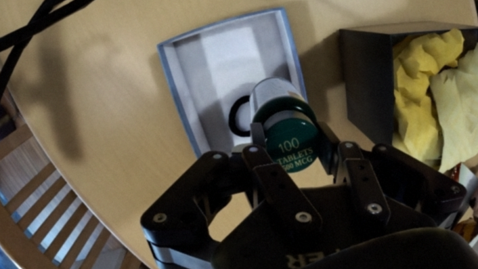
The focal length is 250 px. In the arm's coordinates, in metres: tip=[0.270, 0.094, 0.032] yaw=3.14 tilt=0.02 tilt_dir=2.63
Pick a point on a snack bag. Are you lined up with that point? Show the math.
Snack bag: pixel (468, 229)
Going straight down, the gripper lands at: (270, 98)
Offset right in the picture ~ 0.367 m
Offset up in the picture ~ -0.232 m
Picture right, in the arm's axes = (cos(yaw), sin(yaw)) = (cos(3.14), sin(3.14)) = (-1.000, 0.002)
Picture up, in the arm's axes = (-sin(yaw), cos(yaw)) = (-0.002, -1.000)
Move = offset right * picture right + offset up * picture up = 0.367 * (-1.000, 0.002) + (-0.232) * (-0.002, -1.000) = (-0.367, 0.233) m
Target = tip + move = (0.270, 0.094) + (-0.367, 0.233) = (-0.097, 0.327) m
Distance to move = sqrt((-0.367)**2 + 0.233**2) = 0.435 m
Lined up (within 0.02 m)? 0.435 >= 0.02, so no
